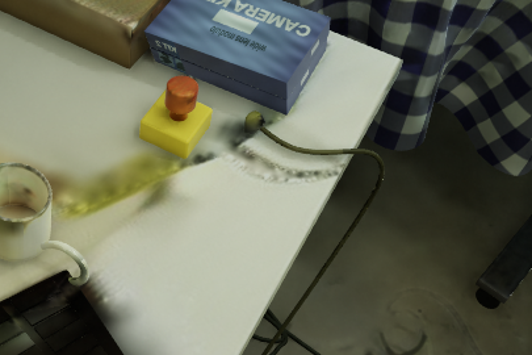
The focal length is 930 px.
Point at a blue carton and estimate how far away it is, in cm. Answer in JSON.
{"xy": [213, 29], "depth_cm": 120.6}
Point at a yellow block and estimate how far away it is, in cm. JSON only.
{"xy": [184, 122], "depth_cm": 114.5}
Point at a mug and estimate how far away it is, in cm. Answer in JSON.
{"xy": [5, 220], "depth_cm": 96.9}
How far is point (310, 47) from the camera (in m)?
1.207
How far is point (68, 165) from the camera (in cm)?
112.5
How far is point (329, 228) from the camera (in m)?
2.062
